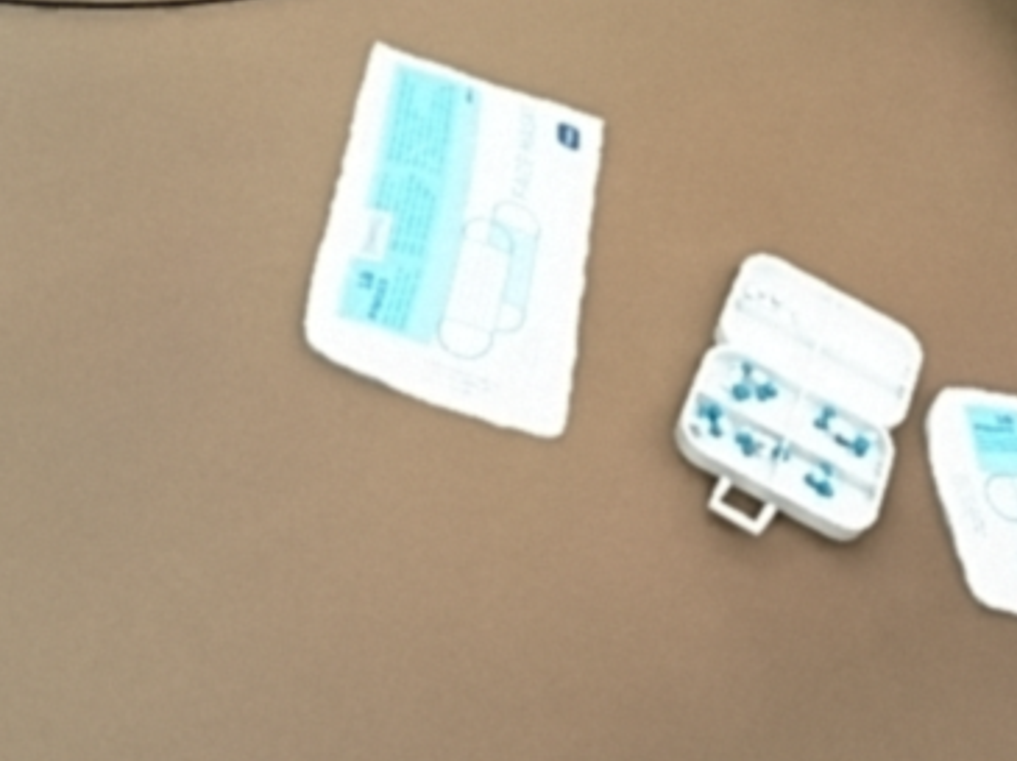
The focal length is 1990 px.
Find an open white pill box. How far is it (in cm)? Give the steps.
Position in the image: (784, 383)
Opposite edges: (699, 370), (891, 448)
Span in pixels = sqrt((891 - 699)**2 + (448 - 370)**2) = 207 px
Actual span ~ 11.5 cm
Depth = focal length * actual span / span in pixels = 1990 * 11.5 / 207 = 110.6 cm
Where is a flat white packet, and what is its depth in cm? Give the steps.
Position in the image: (441, 238)
Opposite edges: (331, 206), (581, 270)
Span in pixels = sqrt((581 - 331)**2 + (270 - 206)**2) = 258 px
Actual span ~ 14.7 cm
Depth = focal length * actual span / span in pixels = 1990 * 14.7 / 258 = 113.4 cm
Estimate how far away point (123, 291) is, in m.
1.023
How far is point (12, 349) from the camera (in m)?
0.977
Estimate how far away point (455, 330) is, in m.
1.061
